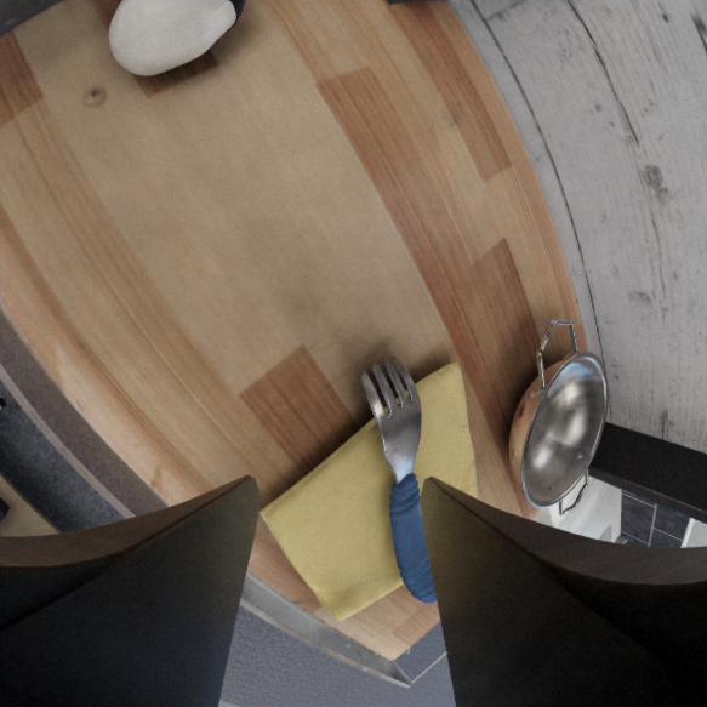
In camera coordinates, the white oval toy seen at (157, 24) has a depth of 7.3 cm.
The camera's distance to the blue handled fork seen at (399, 426) comes out to 14.6 cm.
The estimated depth of the spot at pixel (97, 381) from the camera is 10.9 cm.
The white oval toy seen at (157, 24) lies at a distance from the silver metal pan seen at (560, 428) of about 29.4 cm.
The z-distance from the camera to the silver metal pan seen at (560, 428) is 23.3 cm.
Depth comparison of the spot at pixel (24, 194) and the spot at pixel (514, 182): the farther is the spot at pixel (514, 182).
Depth-wise, of the spot at pixel (245, 306) and the spot at pixel (448, 532), the nearer is the spot at pixel (448, 532).
Out of the spot at pixel (210, 526) and the spot at pixel (26, 429), closest to the camera is the spot at pixel (210, 526).
